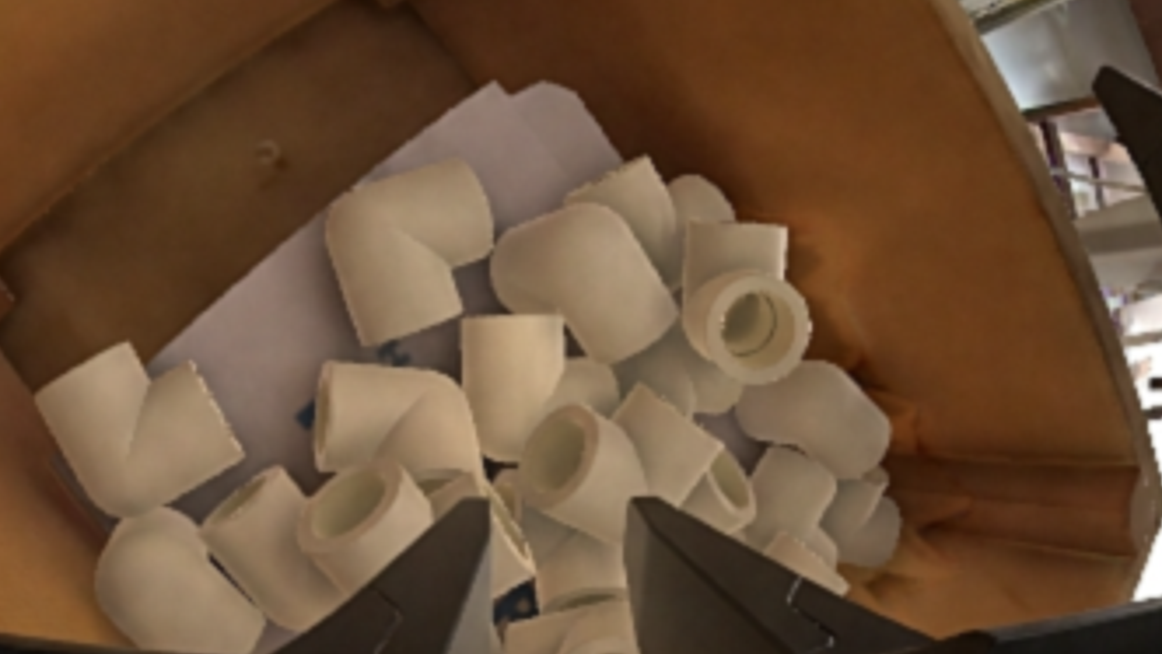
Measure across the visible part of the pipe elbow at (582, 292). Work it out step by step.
Actual size ≈ 5.2 cm
Endpoints: (535, 217), (624, 359)
Size in pixels = sqrt((624 - 535)^2 + (359 - 217)^2) = 168 px
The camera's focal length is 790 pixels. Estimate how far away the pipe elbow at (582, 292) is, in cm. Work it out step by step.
Depth = focal length * actual size / size in pixels = 790 * 5.2 / 168 = 24.5 cm
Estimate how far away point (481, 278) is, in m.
0.266
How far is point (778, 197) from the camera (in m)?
0.287
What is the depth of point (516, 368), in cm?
23.7
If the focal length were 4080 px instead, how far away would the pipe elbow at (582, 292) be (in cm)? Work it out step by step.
Depth = focal length * actual size / size in pixels = 4080 * 5.2 / 168 = 126.3 cm
